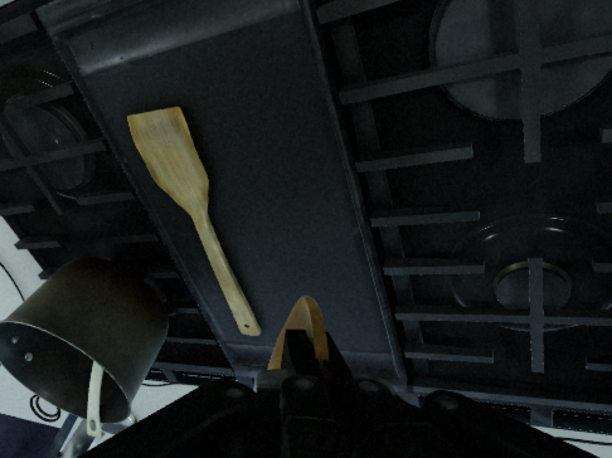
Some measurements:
Move the end effector until it points at the wooden utensil at (158, 151) — how far in each direction, sideways and vertical?
1: right: 0.090 meters and up: 0.064 meters
2: left: 0.090 meters and up: 0.064 meters
3: right: 0.090 meters and down: 0.064 meters
4: left: 0.090 meters and down: 0.064 meters
2: left: 0.090 meters and up: 0.064 meters

Say whether the arm needs to shift left or right to align with the dark pot at (97, 297).
1: right
2: left
2: left

Estimate how far from the lens the wooden utensil at (158, 151) is.
1: 0.444 meters
2: 1.549 meters
3: 0.829 meters
1: 0.444 meters

Forward gap along the gripper's pointing direction between gripper tips and the dark pot at (97, 297)?
1: 0.367 meters
2: 0.250 meters
1: 0.367 meters

